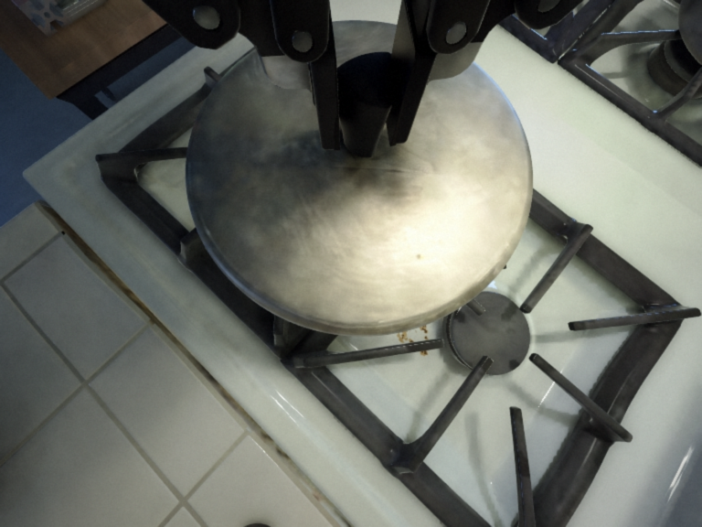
[INFO] viewer distance to the grate at pixel 590,49: 10.8 inches.
[INFO] range to the point at 15,414: 7.7 inches.
[INFO] nearest to cam (the point at 668,500|the point at 613,125): The point at 668,500.
[INFO] the point at 195,208 distance to camera: 4.6 inches.
[INFO] the point at 594,518 depth (from camera): 7.9 inches.
[INFO] line length the point at 594,518 to the grate at pixel 590,49: 16.4 inches.
[INFO] the point at 477,453 depth estimate: 9.2 inches.
